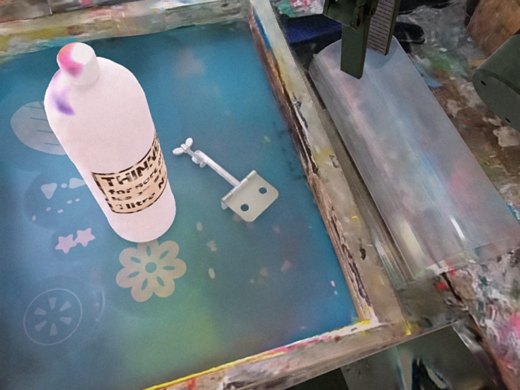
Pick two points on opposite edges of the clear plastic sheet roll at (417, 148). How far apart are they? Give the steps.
Real size ≈ 12.4 cm
Endpoints: (362, 177), (456, 129)
Size in the image = √((456 − 362)² + (177 − 129)²) = 106 px
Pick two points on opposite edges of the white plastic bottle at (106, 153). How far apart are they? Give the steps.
Real size ≈ 7.3 cm
Endpoints: (74, 164), (157, 138)
Size in the image = √((157 − 74)² + (164 − 138)²) = 87 px
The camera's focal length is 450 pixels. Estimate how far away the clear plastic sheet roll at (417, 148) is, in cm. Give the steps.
Distance from the camera = focal length × real size ÷ size in the image = 450 × 12.4 ÷ 106 = 52.6 cm
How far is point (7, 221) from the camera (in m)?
0.52
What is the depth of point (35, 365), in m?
0.45
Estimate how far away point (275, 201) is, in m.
0.55
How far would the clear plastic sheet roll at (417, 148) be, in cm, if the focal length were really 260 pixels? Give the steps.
Distance from the camera = focal length × real size ÷ size in the image = 260 × 12.4 ÷ 106 = 30.4 cm
